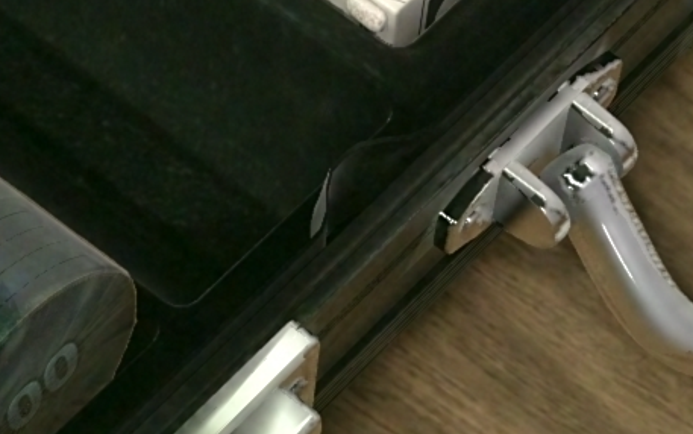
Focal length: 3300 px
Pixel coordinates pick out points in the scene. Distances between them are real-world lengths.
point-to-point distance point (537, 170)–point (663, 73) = 38 millimeters
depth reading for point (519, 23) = 423 millimeters
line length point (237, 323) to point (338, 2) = 58 millimeters
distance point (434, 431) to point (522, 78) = 46 millimeters
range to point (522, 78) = 408 millimeters
